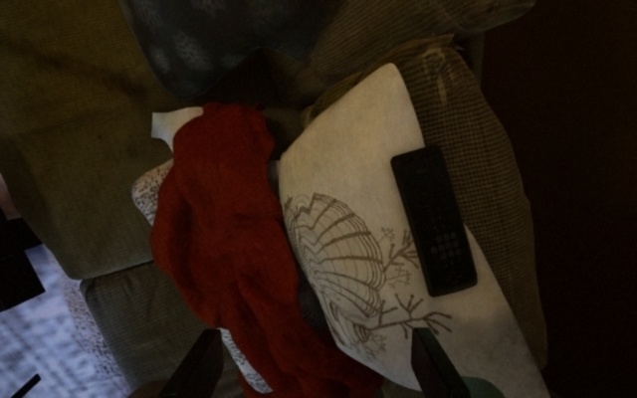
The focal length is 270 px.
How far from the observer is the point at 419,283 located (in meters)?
0.306

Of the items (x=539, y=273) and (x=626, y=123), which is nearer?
(x=626, y=123)

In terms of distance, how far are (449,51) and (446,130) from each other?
86mm

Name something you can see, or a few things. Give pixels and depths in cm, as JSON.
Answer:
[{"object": "black remote", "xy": [456, 260], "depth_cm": 28.4}]

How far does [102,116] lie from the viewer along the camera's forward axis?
0.598 meters

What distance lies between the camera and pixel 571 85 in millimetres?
517

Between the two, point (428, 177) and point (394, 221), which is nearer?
point (428, 177)

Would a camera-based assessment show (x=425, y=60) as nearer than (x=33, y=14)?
Yes

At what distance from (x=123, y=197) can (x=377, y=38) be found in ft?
2.033

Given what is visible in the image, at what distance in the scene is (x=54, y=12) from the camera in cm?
55.6

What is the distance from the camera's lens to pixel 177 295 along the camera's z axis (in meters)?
0.707

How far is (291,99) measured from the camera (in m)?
0.619

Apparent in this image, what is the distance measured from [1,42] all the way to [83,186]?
0.311 meters

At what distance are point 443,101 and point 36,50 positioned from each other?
0.780 metres

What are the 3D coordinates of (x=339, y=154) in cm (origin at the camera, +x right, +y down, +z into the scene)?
(2.5, -5.2, 32.2)

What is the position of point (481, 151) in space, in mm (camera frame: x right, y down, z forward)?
(196, -57, 330)

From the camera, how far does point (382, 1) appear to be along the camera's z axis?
0.342 metres

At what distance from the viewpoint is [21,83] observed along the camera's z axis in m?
0.558
